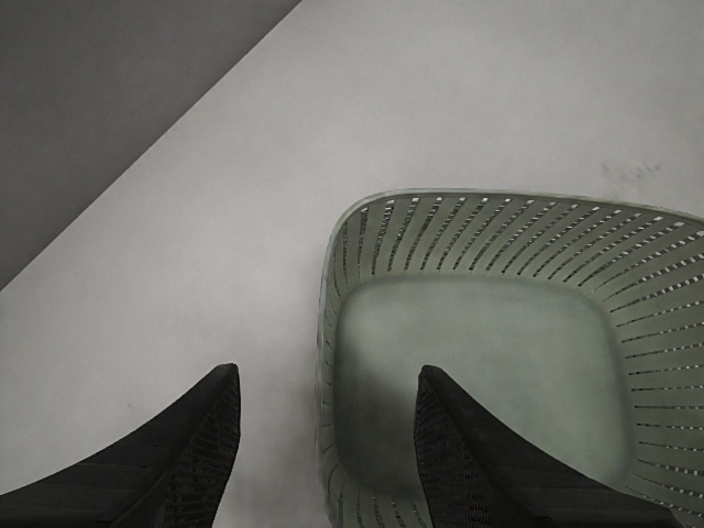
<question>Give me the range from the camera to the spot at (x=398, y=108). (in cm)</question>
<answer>33.2</answer>
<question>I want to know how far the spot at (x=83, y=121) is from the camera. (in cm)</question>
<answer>23.3</answer>
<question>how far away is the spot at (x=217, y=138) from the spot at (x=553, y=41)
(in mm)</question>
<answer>288</answer>
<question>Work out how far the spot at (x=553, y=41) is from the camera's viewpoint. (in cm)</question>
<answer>37.8</answer>
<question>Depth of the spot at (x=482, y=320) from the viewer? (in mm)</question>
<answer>283</answer>
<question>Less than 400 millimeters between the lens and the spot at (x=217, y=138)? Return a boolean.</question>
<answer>true</answer>
